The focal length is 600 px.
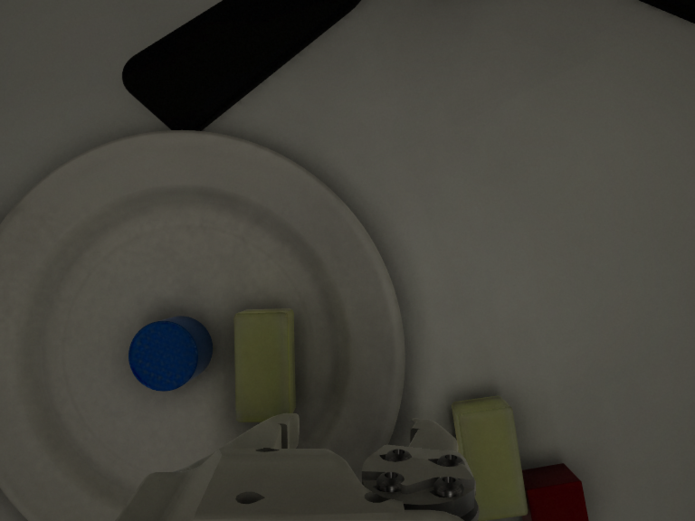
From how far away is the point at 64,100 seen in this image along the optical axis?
246 mm

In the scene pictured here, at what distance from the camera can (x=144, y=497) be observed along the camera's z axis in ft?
0.371

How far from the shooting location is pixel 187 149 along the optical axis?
23.1cm

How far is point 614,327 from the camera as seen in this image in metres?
0.237

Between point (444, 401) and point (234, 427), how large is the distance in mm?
84

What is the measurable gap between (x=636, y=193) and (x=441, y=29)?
0.101 meters

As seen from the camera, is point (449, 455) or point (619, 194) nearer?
point (449, 455)

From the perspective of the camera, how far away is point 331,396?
0.787 ft

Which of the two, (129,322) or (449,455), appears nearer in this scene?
(449,455)

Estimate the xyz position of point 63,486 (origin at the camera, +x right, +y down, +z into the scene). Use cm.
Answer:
(-11.1, 8.8, 23.5)

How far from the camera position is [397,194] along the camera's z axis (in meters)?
0.241

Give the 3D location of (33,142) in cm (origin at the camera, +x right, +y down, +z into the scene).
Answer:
(-12.8, -4.8, 24.6)

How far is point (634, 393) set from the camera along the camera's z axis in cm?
23.7

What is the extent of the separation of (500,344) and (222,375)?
11.2 centimetres

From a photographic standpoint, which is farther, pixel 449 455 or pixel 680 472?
pixel 680 472

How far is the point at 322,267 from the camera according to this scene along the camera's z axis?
23.6 cm

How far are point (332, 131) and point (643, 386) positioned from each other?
159 millimetres

